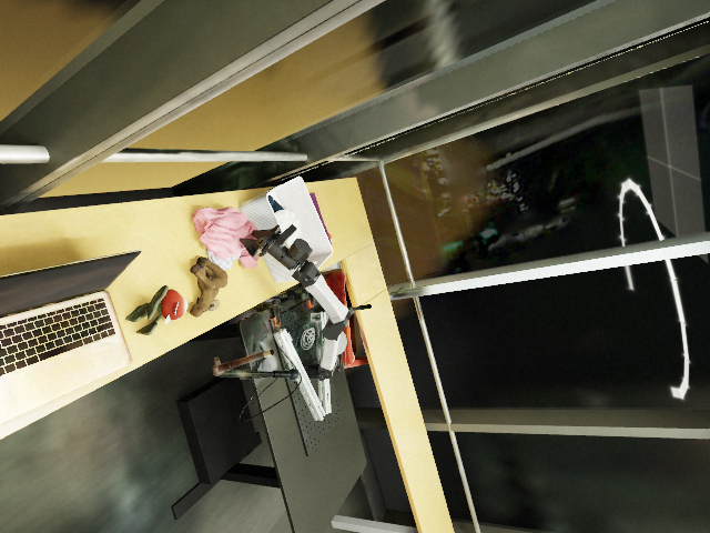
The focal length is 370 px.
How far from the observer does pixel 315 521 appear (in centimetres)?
156.5

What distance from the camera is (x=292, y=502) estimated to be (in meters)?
1.46

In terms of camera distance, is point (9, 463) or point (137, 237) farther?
point (9, 463)

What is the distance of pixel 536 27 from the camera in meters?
1.21

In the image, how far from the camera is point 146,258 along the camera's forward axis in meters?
1.12

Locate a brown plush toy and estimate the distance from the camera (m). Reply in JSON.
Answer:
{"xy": [209, 295], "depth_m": 1.223}

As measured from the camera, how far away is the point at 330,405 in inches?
66.89

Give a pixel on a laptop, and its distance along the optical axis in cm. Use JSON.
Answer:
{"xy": [29, 358], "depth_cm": 83.2}

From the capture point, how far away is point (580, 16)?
3.778ft

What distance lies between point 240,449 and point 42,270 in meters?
1.68

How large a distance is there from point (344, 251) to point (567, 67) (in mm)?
1355

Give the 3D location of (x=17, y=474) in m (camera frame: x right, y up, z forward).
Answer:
(-1.216, -0.749, 1.344)

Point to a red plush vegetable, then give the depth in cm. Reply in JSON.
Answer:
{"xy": [171, 311], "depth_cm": 109.9}

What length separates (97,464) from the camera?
1.56 m

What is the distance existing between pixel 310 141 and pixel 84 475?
1.67m

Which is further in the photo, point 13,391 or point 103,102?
point 13,391

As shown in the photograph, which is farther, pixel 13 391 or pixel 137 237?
pixel 137 237

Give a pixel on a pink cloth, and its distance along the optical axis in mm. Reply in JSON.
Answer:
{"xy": [223, 237], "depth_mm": 1280}

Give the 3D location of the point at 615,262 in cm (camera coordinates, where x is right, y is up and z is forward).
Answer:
(143.0, 2.1, 205.1)

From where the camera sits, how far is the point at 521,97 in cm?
209.1

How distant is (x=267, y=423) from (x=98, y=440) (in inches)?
31.02
